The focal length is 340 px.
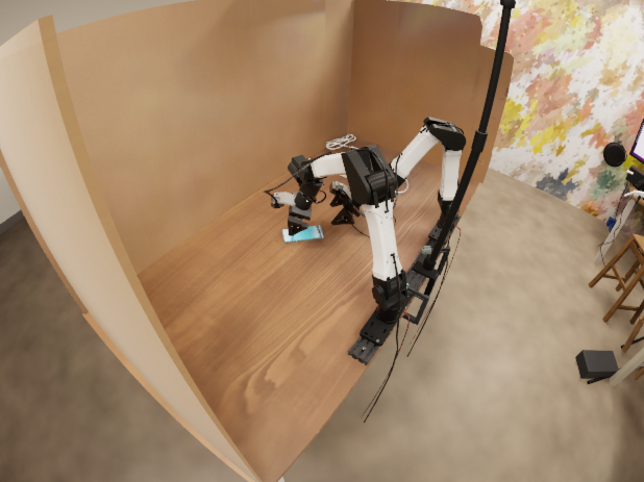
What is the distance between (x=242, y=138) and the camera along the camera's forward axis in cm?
123.4

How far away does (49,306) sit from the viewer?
173.5cm

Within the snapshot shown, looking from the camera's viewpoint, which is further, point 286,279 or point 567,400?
point 567,400

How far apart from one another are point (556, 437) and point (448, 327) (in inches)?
36.01

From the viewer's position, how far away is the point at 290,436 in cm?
69.6

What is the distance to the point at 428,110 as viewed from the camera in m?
1.564

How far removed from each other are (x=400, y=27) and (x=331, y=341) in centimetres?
143.1

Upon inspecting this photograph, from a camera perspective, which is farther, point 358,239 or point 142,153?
point 358,239

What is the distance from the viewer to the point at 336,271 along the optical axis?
110.6cm

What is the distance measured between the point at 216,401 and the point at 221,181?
80.1cm

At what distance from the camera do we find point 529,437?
129.6cm

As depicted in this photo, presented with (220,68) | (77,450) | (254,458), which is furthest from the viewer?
(77,450)

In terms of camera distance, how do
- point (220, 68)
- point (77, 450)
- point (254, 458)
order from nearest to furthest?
1. point (254, 458)
2. point (220, 68)
3. point (77, 450)

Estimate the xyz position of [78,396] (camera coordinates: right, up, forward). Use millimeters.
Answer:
(-1270, -815, 1332)

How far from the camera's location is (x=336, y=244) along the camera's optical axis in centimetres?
120.5

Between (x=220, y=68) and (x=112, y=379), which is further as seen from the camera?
(x=112, y=379)

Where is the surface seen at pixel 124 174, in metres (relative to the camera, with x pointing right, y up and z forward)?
(-0.572, 0.200, 0.863)

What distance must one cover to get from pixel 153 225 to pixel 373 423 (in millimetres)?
1256

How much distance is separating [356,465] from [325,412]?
76.2 cm

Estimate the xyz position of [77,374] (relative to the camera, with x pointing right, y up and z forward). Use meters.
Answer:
(-1.333, -0.730, 1.425)

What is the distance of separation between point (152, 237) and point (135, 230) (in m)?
0.080

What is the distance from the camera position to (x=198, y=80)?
945 mm

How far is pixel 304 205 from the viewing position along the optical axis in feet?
3.439
